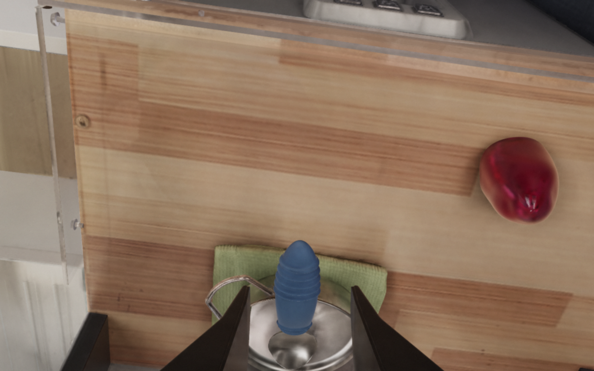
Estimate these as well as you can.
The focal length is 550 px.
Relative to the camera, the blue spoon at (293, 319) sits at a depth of 30 centimetres.
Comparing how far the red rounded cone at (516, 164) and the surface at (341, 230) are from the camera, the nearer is the red rounded cone at (516, 164).
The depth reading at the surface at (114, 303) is 36 centimetres.
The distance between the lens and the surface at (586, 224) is 32 centimetres.
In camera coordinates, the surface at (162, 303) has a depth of 36 centimetres.
